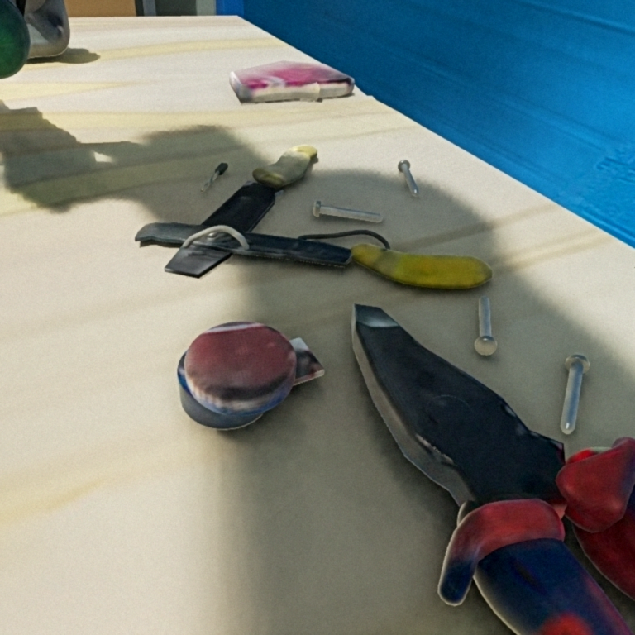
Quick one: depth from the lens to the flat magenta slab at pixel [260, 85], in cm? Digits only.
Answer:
34.5
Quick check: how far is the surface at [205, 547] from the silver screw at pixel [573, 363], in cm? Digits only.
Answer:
12.6
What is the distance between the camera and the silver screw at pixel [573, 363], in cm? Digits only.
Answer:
16.9
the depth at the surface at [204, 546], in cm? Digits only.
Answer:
11.7
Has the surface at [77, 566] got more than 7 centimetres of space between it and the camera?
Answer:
yes
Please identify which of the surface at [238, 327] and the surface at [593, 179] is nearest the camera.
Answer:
surface at [238, 327]
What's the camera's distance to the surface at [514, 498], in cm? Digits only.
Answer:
11.1
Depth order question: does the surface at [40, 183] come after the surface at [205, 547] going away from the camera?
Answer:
yes
